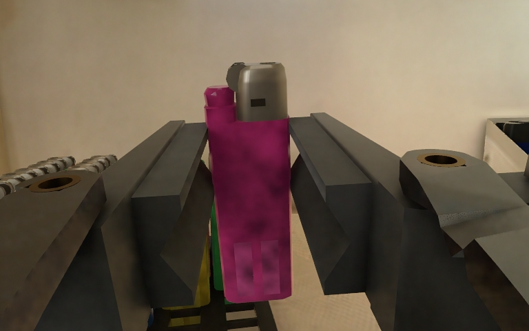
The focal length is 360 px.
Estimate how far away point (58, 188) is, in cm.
4.5
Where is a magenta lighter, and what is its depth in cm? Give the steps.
Position in the image: (265, 184)
Endpoints: (213, 184), (290, 179)
Size in pixels = sqrt((290 - 213)^2 + (184 - 179)^2) = 77 px
Actual size ≈ 2.3 cm
Depth = focal length * actual size / size in pixels = 360 * 2.3 / 77 = 10.8 cm
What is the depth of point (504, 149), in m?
0.33
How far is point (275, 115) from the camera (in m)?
0.10
